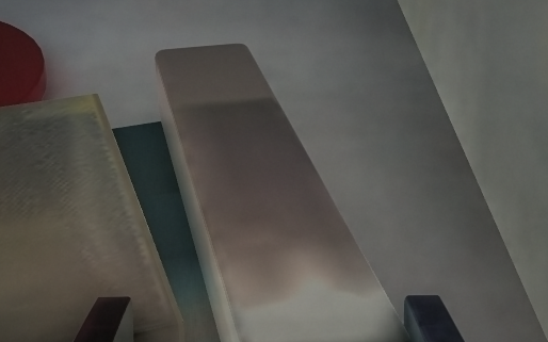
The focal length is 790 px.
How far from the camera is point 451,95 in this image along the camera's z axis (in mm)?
320

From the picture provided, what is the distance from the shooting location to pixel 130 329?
0.164 m

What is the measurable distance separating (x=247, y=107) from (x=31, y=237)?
0.254 feet

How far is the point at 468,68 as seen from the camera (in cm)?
29.4

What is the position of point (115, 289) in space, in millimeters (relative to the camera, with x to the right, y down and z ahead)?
(-37, 28, 184)

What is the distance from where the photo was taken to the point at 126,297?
16.3 centimetres

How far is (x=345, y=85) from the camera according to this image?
34.9cm

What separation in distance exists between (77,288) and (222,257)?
0.035 m

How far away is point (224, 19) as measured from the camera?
0.414 m

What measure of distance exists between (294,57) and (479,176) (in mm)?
126

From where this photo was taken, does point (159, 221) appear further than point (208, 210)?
Yes

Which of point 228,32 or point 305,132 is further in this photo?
point 228,32

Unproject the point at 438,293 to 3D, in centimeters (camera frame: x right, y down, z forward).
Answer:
(4.8, 3.6, 23.2)

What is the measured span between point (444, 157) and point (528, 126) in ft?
0.226

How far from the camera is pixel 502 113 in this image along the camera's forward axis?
0.254 metres

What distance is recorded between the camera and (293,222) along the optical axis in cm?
19.2

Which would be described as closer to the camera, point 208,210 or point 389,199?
point 208,210
